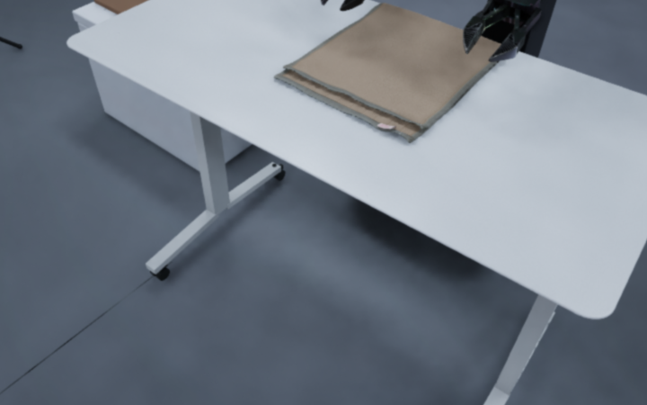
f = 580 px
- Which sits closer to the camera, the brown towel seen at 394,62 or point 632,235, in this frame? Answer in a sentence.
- That's point 632,235.
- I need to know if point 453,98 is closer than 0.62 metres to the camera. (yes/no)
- no
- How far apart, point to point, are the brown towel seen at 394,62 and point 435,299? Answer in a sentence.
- My estimate is 0.83 metres.
